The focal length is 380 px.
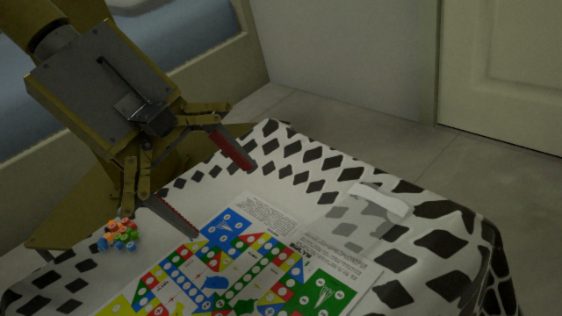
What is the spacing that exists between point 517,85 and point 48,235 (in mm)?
1368

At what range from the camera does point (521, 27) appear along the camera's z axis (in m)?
1.036

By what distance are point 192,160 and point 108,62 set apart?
0.770 m

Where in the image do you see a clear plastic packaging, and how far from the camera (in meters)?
[348,213], 0.485 meters

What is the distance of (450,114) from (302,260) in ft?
3.630

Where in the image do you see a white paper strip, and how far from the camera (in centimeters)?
(399,210), 46.3 centimeters

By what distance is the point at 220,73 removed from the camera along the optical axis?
1777mm

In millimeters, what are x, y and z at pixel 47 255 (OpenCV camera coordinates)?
(-609, 256, 997)

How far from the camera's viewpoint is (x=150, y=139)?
0.358 metres

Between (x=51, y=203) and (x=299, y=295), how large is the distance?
1351 mm

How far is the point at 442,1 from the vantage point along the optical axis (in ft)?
3.765

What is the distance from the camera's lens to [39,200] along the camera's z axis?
1.403 metres

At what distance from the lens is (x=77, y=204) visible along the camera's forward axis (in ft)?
3.434

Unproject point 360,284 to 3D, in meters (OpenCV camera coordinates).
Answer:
(0.084, 0.134, 0.404)

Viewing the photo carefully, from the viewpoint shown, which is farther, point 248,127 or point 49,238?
point 248,127

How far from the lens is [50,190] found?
4.655 feet

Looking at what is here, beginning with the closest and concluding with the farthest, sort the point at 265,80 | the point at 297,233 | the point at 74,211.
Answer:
the point at 297,233
the point at 74,211
the point at 265,80

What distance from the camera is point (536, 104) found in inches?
44.00
